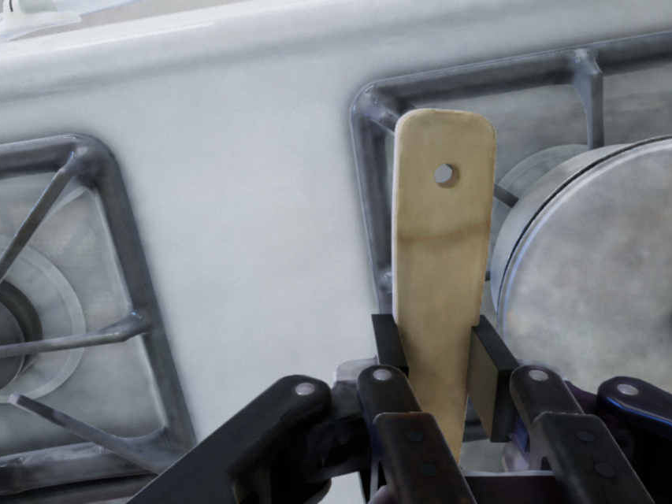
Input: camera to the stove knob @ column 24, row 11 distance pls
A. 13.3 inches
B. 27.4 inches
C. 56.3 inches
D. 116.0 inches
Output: A.
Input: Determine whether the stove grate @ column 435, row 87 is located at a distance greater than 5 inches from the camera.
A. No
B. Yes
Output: B.
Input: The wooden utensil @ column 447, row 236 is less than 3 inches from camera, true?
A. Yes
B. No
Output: B.
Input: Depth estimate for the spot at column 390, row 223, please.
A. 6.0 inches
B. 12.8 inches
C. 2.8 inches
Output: B.
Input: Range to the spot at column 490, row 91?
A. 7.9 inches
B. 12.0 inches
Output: B.
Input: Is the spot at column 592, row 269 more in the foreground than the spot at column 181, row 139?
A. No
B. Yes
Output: B.
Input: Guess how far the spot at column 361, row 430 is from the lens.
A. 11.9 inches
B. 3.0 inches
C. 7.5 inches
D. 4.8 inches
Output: D.
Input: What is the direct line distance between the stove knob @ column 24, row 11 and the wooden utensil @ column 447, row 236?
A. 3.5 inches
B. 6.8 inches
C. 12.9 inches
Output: C.
